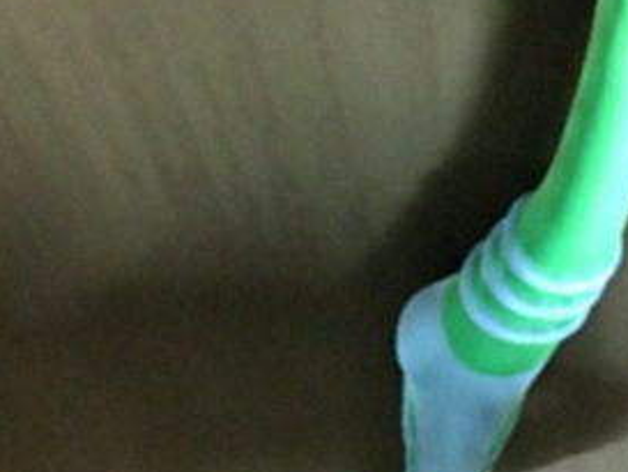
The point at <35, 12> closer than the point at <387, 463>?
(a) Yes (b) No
(a) Yes
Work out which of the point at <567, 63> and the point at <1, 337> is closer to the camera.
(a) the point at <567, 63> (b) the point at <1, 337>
(a) the point at <567, 63>
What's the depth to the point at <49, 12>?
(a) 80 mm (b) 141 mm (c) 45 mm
(a) 80 mm
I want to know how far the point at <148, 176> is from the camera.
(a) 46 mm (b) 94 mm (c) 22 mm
(b) 94 mm
